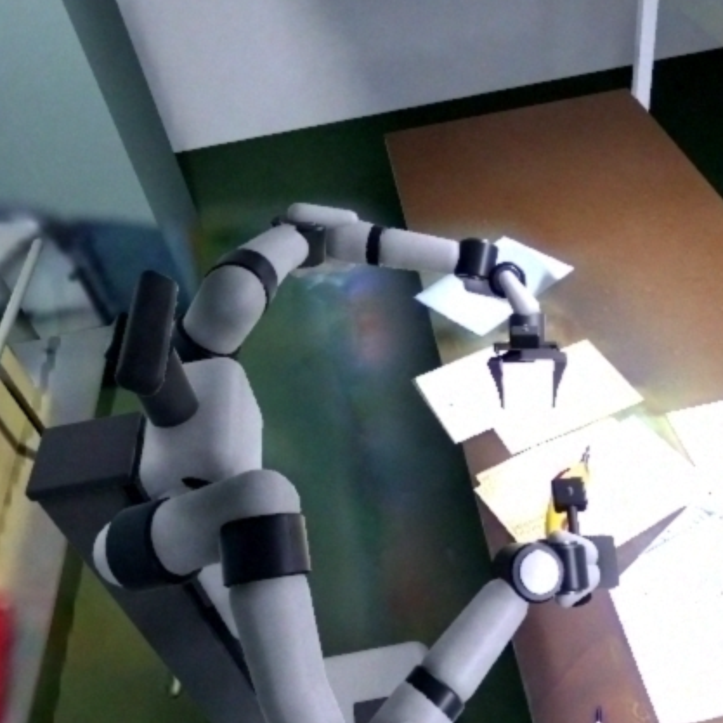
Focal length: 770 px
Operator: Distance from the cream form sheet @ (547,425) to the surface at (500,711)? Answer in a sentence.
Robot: The distance from the surface at (500,711) to the cream form sheet @ (547,425) is 0.86 meters.
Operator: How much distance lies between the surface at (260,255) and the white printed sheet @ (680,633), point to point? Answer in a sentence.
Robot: Taking depth into account, the surface at (260,255) and the white printed sheet @ (680,633) are 0.78 meters apart.
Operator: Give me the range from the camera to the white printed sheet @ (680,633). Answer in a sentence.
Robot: The white printed sheet @ (680,633) is at a depth of 1.03 meters.
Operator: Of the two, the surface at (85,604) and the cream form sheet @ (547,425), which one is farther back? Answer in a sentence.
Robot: Comparing how far the surface at (85,604) and the cream form sheet @ (547,425) are from the camera, the farther is the surface at (85,604).
